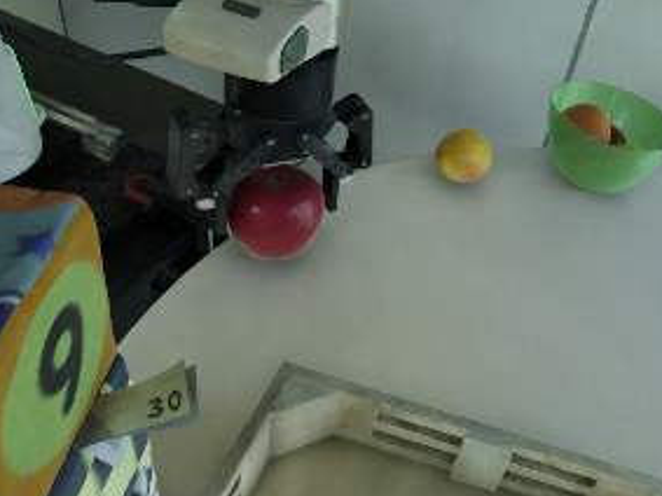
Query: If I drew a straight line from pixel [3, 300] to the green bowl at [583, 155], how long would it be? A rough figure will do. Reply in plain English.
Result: My estimate is 22 inches.
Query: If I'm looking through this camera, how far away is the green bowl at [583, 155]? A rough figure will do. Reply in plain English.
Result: Somewhere near 24 inches.
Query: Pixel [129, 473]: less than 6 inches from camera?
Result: no
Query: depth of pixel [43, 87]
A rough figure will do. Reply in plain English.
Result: That's 34 inches.
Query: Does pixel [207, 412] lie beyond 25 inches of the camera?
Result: no
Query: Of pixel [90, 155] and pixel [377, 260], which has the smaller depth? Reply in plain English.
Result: The closer one is pixel [377, 260].
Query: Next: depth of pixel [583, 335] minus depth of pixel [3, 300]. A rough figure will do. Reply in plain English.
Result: It's 12 inches farther away.
